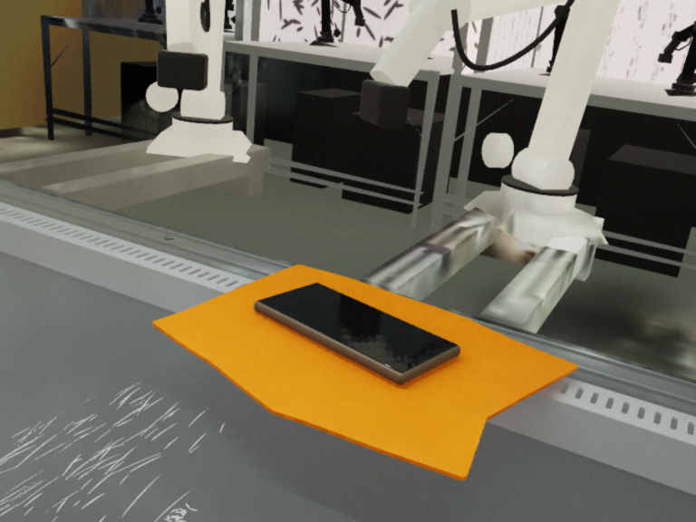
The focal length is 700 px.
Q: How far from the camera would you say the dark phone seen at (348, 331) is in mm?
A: 538 mm
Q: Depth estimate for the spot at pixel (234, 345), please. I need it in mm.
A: 519 mm
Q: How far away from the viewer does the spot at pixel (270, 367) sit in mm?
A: 494 mm
